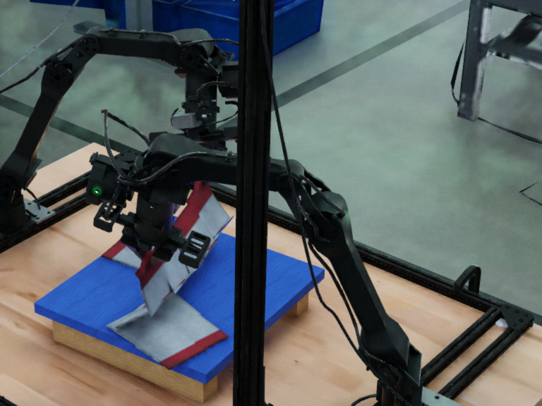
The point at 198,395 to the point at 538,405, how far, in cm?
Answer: 56 cm
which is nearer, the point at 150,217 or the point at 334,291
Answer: the point at 150,217
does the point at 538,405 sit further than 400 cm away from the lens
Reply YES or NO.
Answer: NO
